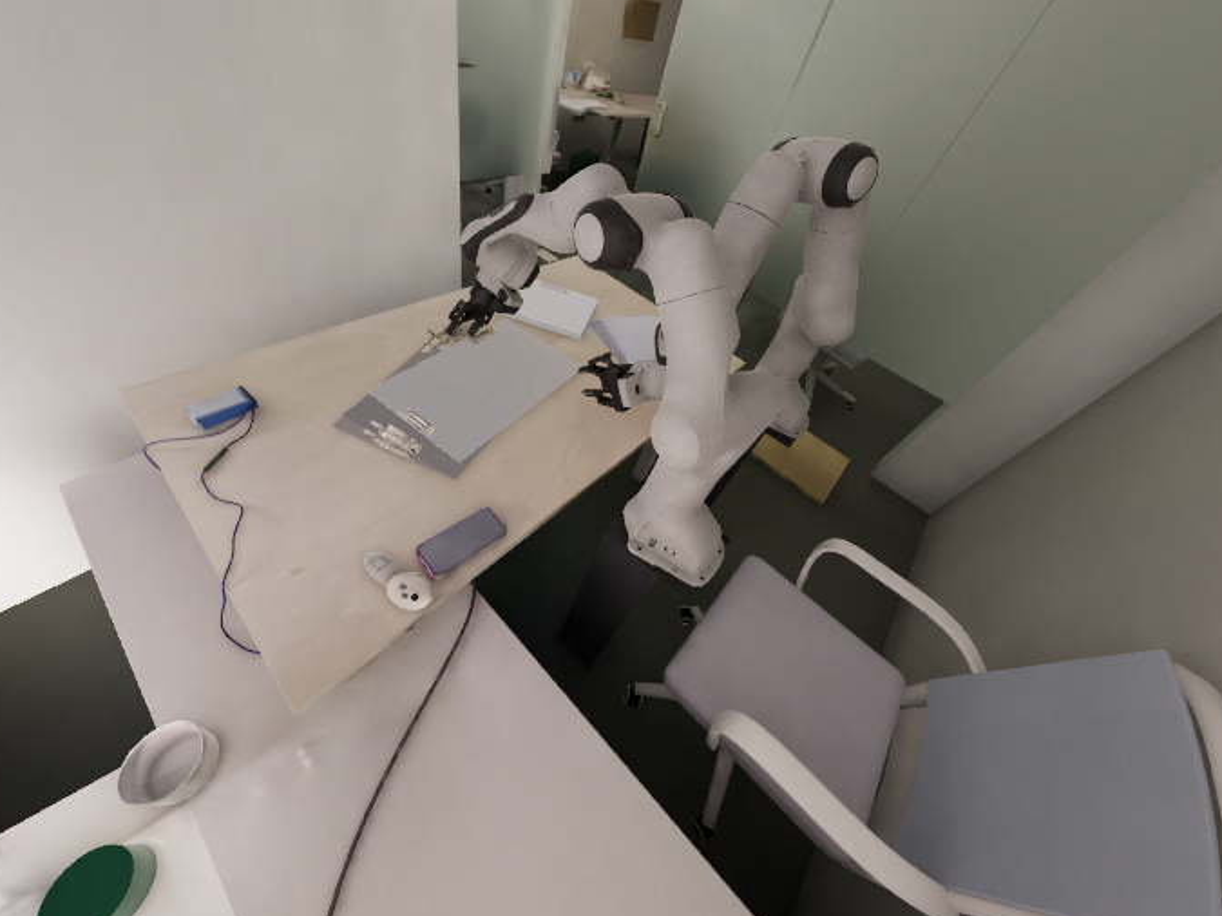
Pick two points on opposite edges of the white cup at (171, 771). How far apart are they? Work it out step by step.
True span ≈ 10.0 cm
Opposite edges: (140, 740), (192, 792)
Apparent span = √((192 − 140)² + (792 − 740)²) = 74 px
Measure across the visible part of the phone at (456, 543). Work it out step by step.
True span ≈ 15.9 cm
Opposite edges: (423, 565), (497, 518)
Apparent span = √((497 − 423)² + (565 − 518)²) = 88 px
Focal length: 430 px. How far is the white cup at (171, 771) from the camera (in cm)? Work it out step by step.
Distance = focal length × true span / apparent span = 430 × 10.0 / 74 = 58.1 cm
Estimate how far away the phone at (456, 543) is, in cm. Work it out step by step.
Distance = focal length × true span / apparent span = 430 × 15.9 / 88 = 77.7 cm
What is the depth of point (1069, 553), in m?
1.170
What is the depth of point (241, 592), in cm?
70.5
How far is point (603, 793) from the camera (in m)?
0.685
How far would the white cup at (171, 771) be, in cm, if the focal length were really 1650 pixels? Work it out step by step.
Distance = focal length × true span / apparent span = 1650 × 10.0 / 74 = 223.0 cm
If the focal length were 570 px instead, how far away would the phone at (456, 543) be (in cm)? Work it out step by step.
Distance = focal length × true span / apparent span = 570 × 15.9 / 88 = 103.0 cm
